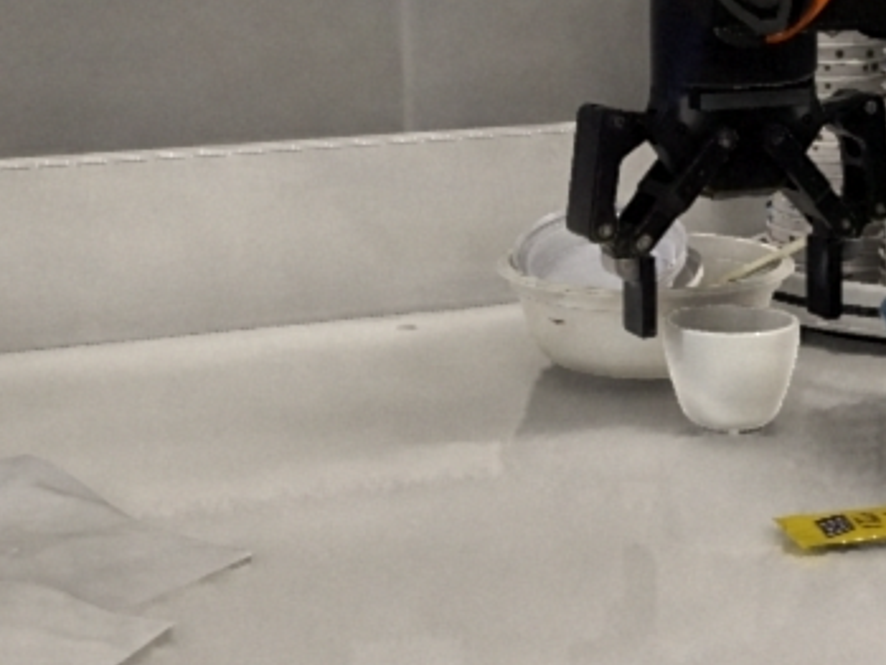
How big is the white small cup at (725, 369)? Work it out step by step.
Real size ~ 5.5 cm
Edges: (670, 369), (792, 369)
Size in pixels = 792 - 670 = 122 px
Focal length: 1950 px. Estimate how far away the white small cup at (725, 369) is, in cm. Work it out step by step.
Depth = focal length * real size / size in pixels = 1950 * 5.5 / 122 = 87.9 cm
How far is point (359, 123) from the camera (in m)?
1.13
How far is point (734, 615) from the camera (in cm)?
67.8
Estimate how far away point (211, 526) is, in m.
0.78
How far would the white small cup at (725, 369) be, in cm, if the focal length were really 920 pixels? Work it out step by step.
Depth = focal length * real size / size in pixels = 920 * 5.5 / 122 = 41.5 cm
